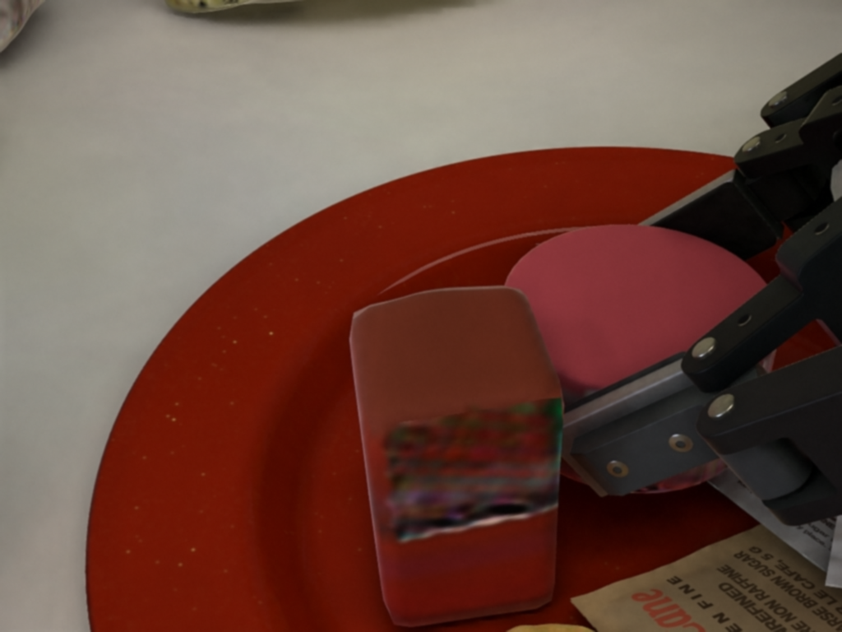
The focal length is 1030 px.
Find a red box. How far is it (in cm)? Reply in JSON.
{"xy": [476, 420], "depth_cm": 18.9}
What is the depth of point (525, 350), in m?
0.198
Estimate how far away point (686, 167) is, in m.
0.330
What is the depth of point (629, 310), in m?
0.241
